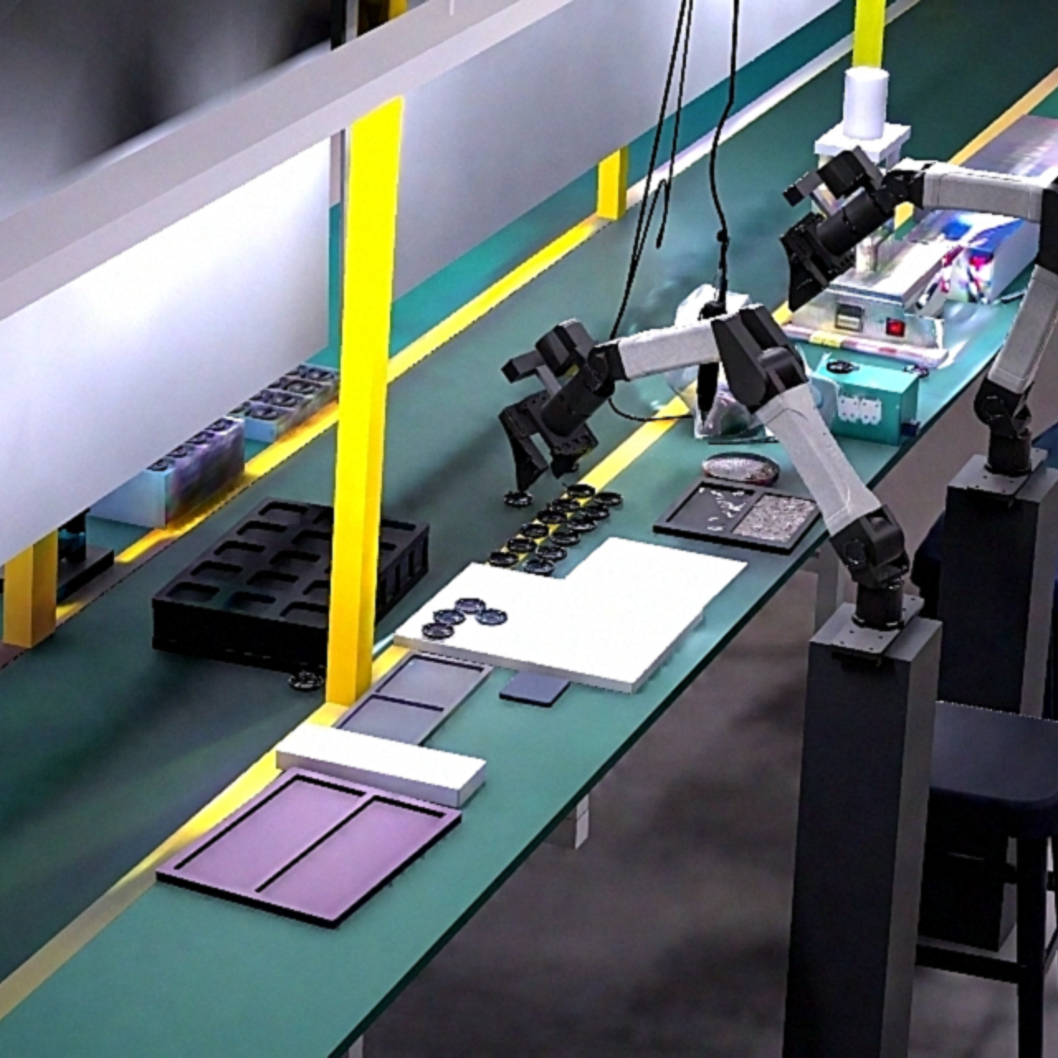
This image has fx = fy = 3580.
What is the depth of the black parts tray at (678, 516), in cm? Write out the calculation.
True size ≈ 20.4 cm
Opposite edges: (673, 503), (811, 527)
Apparent size = sqrt((811 - 673)^2 + (527 - 503)^2) = 140 px
Distance from the camera = focal length * true size / apparent size = 3580 * 20.4 / 140 = 521.7 cm
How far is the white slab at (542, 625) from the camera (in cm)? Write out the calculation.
True size ≈ 33.9 cm
Opposite edges: (428, 603), (671, 651)
Apparent size = sqrt((671 - 428)^2 + (651 - 603)^2) = 248 px
Distance from the camera = focal length * true size / apparent size = 3580 * 33.9 / 248 = 489.4 cm
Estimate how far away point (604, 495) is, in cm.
512.0
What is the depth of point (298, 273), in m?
4.17
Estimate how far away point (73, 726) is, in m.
4.37
